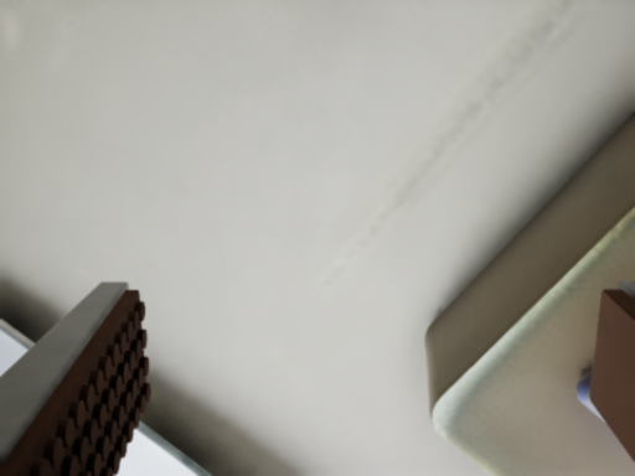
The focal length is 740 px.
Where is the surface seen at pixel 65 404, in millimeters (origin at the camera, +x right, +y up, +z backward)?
(-29, -19, -84)

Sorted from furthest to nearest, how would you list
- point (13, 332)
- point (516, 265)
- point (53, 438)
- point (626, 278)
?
point (13, 332) → point (516, 265) → point (626, 278) → point (53, 438)

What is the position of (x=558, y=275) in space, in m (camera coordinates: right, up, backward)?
(0.048, -0.007, -0.146)

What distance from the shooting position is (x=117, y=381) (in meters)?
0.10

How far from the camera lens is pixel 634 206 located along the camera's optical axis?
5.45 inches

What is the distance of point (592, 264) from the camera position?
143mm

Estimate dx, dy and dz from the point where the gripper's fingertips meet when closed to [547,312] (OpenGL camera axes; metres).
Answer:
(0.037, -0.001, -0.015)

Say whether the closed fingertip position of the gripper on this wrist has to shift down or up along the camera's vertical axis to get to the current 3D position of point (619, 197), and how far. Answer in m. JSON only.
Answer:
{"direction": "up", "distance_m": 0.022}

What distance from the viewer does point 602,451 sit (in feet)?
0.52

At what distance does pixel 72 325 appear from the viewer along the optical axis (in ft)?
0.33

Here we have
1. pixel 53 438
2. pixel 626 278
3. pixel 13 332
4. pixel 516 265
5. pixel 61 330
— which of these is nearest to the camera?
pixel 53 438

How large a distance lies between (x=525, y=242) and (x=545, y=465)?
50 millimetres

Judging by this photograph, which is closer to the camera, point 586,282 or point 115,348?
point 115,348

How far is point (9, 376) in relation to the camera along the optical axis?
0.09 metres

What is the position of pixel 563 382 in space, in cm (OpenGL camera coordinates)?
(5.1, -3.0, -15.3)

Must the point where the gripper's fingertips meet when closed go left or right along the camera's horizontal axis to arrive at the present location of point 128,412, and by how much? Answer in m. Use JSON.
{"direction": "left", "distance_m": 0.037}

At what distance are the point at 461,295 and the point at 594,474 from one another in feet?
0.16

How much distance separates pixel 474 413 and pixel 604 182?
56mm

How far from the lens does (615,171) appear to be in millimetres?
153

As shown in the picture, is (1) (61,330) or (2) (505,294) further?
(2) (505,294)

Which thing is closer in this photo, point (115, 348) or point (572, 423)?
point (115, 348)

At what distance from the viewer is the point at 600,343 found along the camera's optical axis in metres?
0.12

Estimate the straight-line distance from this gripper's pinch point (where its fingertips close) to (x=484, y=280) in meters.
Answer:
0.05

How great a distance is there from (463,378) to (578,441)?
2.9 centimetres

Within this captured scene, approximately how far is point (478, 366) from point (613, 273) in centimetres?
3.3

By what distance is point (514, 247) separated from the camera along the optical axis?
17.4 cm
